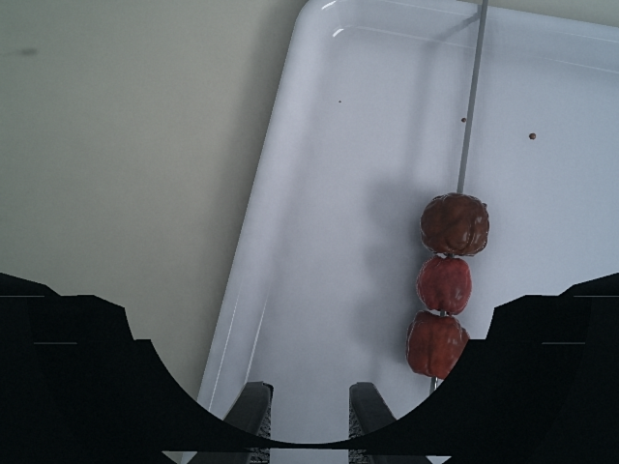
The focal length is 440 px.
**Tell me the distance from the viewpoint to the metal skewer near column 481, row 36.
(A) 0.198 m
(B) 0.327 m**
A

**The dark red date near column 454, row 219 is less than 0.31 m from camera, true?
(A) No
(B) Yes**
B

